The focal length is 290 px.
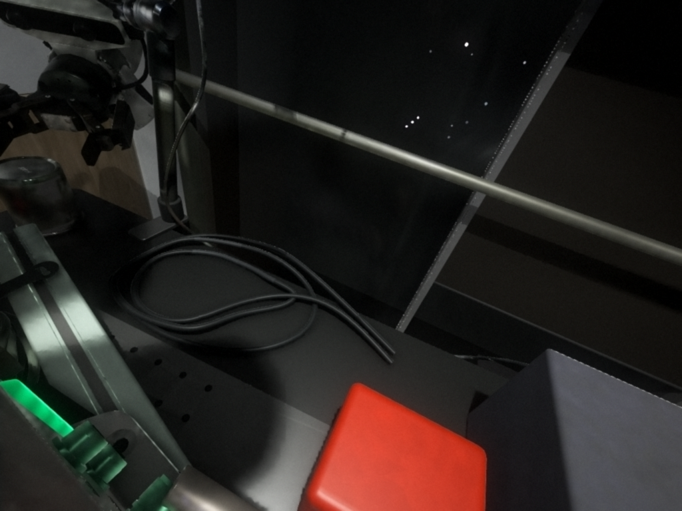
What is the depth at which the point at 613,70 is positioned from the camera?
25.85 inches

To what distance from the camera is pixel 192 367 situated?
25.3cm

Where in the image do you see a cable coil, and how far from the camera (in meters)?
(166, 322), 0.278 meters

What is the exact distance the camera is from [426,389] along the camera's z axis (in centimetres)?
29.2

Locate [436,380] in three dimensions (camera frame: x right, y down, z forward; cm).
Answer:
(9.9, 12.9, 30.2)

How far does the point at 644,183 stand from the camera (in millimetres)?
744

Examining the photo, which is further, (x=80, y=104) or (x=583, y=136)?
(x=583, y=136)

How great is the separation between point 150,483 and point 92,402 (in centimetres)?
7.1

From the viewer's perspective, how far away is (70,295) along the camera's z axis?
0.780 ft

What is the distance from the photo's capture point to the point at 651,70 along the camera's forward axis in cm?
63.5

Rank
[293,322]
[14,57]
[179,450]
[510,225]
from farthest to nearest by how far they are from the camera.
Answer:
[510,225]
[14,57]
[293,322]
[179,450]

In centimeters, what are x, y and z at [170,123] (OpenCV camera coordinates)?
(-18.9, -14.7, 32.5)

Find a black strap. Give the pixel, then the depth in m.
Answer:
(29, 275), 0.242 m

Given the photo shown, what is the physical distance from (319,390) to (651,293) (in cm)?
112.8

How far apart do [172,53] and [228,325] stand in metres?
0.278

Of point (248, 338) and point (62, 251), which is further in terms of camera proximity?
point (62, 251)

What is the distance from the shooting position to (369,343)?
31.9 cm

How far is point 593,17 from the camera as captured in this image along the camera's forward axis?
2.053 ft

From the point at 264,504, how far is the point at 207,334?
15.2 centimetres
